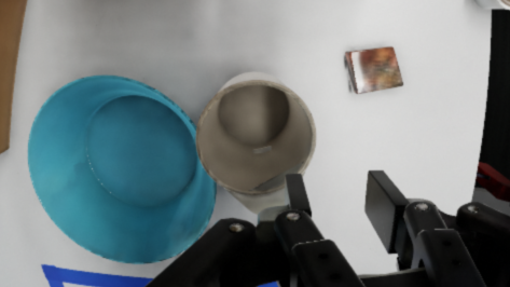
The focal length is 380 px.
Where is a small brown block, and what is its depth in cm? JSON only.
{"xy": [383, 70], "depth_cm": 33.1}
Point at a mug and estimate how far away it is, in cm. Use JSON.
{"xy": [276, 123], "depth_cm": 35.5}
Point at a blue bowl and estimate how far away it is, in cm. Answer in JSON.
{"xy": [114, 175], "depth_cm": 37.0}
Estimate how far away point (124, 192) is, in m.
0.374
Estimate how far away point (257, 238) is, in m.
0.118
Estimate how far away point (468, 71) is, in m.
0.344
